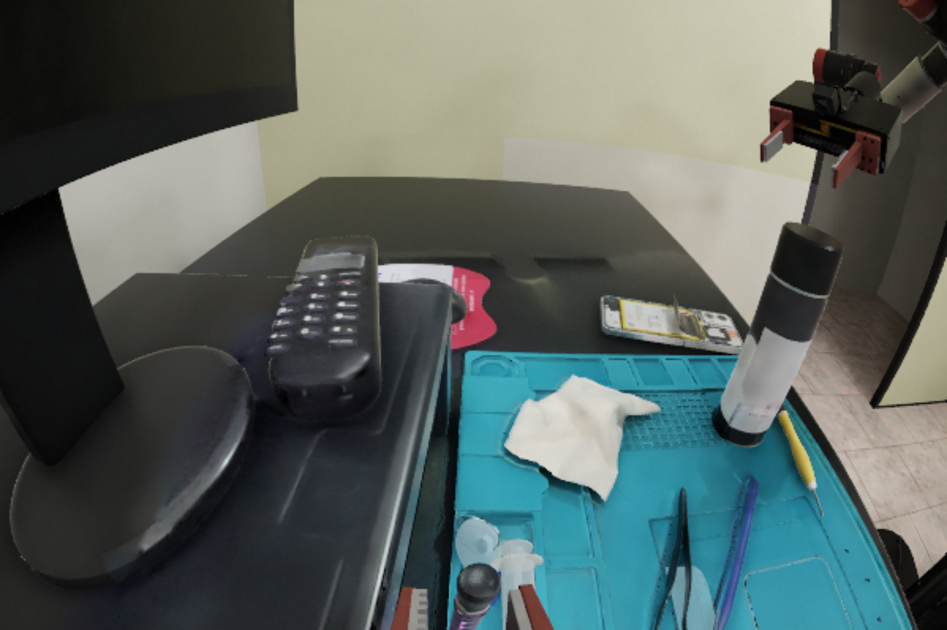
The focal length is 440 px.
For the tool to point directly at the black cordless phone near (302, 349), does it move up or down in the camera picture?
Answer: up
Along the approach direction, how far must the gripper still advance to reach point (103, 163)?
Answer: 1.6 cm
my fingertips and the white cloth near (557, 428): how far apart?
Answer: 18.8 cm
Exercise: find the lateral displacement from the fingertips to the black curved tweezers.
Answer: right by 13.4 cm
